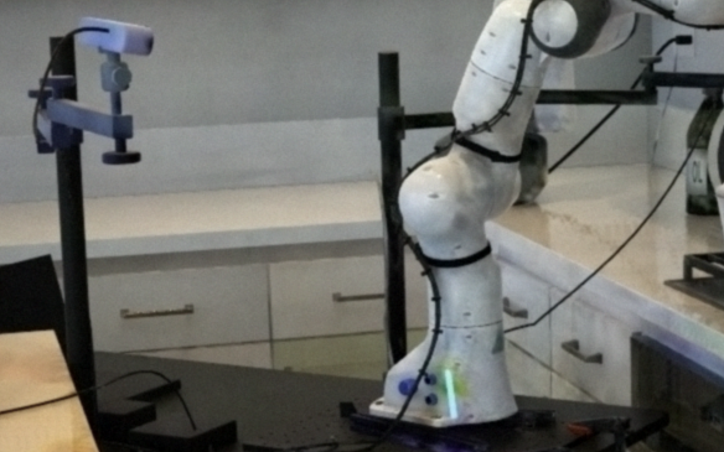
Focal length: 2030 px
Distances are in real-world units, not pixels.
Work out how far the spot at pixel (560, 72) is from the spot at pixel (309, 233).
about 2.1 feet
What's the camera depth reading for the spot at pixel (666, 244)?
about 12.5 feet
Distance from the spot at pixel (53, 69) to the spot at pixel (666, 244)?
about 4.5 feet
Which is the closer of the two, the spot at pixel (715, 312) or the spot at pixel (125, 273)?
the spot at pixel (715, 312)
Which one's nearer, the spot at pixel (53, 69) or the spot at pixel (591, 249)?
the spot at pixel (53, 69)
